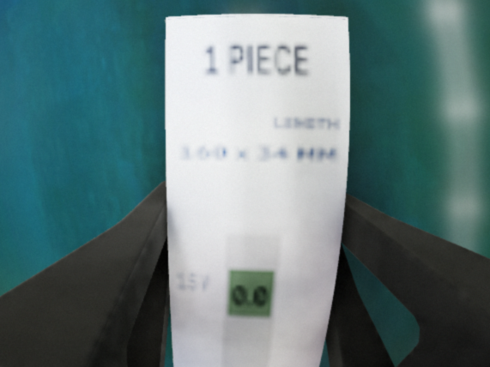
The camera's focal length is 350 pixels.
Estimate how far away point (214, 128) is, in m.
0.076
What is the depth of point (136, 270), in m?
0.050
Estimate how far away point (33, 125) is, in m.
0.155
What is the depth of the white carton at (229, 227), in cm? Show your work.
True size ~ 4.1 cm
Edge pixels: (167, 228), (342, 227)
Apparent size = sqrt((342 - 167)**2 + (228 - 227)**2) = 175 px
Distance from the camera = focal length * true size / apparent size = 350 * 4.1 / 175 = 8.2 cm
